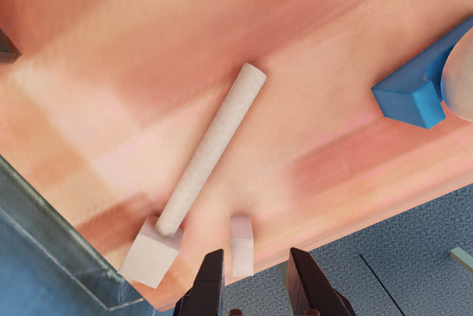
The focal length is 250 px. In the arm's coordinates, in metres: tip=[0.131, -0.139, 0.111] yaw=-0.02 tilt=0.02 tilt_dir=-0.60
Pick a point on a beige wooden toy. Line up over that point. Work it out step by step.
Beige wooden toy: at (141, 257)
Where the gripper would land: (251, 251)
Gap right in the image: about -0.067 m
Gap up in the image: about -0.002 m
Image right, in the arm's axes = (cos(yaw), sin(yaw)) = (cos(-0.02), sin(-0.02)) = (1.000, -0.020)
Image up, in the arm's axes = (-sin(yaw), cos(yaw)) = (0.020, 1.000)
Move = gap right * image right + gap up * image up = -0.067 * (1.000, -0.020) + (-0.002) * (0.020, 1.000) = (-0.067, -0.001) m
Goal = tip + move = (0.131, -0.139) + (-0.067, -0.001) = (0.064, -0.140) m
Length of the move = sqrt((-0.067)^2 + (-0.001)^2) = 0.067 m
Lined up to begin with (within 0.02 m)? 0.067 >= 0.02, so no
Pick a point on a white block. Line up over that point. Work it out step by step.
White block: at (237, 224)
Where the gripper would land: (251, 251)
Gap right in the image: about -0.008 m
Gap up in the image: about 0.010 m
Image right, in the arm's axes = (cos(yaw), sin(yaw)) = (cos(-0.02), sin(-0.02)) = (1.000, -0.020)
Image up, in the arm's axes = (-sin(yaw), cos(yaw)) = (0.020, 1.000)
Move = gap right * image right + gap up * image up = -0.008 * (1.000, -0.020) + 0.010 * (0.020, 1.000) = (-0.008, 0.010) m
Goal = tip + move = (0.131, -0.139) + (-0.008, 0.010) = (0.123, -0.129) m
Length of the move = sqrt((-0.008)^2 + 0.010^2) = 0.013 m
Lined up to begin with (within 0.02 m)? 0.013 < 0.02, so yes
